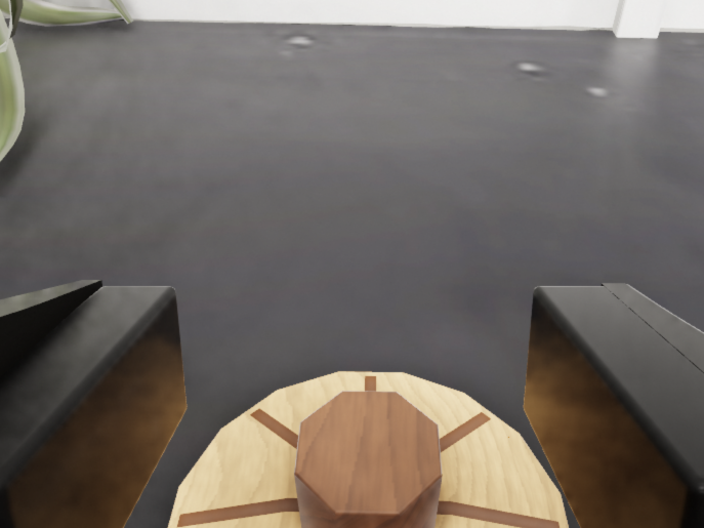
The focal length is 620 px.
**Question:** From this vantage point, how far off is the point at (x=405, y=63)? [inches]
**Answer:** 13.4

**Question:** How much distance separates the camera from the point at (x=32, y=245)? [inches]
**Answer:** 8.7

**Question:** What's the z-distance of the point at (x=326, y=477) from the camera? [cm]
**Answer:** 9.1

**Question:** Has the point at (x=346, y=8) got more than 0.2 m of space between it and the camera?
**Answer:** Yep.

